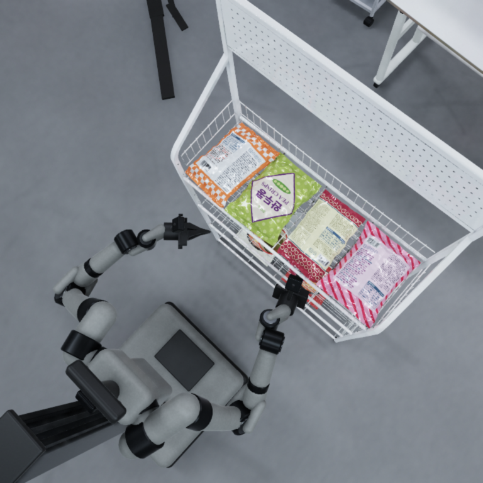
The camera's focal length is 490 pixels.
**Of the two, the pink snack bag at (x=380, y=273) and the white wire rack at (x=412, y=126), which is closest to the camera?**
white wire rack

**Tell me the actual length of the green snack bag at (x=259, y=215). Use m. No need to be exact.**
0.2

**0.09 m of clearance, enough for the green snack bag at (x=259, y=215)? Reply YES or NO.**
NO

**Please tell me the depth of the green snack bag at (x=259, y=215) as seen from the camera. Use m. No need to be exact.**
1.4

